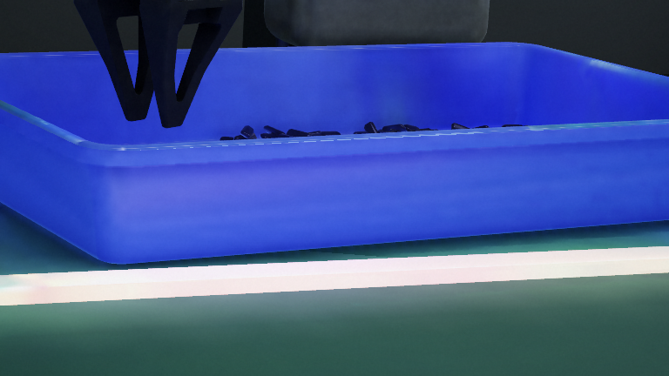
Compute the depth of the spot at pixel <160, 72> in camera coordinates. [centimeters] 107.8 centimeters.
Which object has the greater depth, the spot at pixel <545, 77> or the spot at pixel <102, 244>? The spot at pixel <545, 77>.
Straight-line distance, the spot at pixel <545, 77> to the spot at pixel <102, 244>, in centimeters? 49.1 centimeters.
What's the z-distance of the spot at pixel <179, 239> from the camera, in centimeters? 96.8 centimeters.
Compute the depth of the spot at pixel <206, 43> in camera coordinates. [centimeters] 110.1 centimeters.
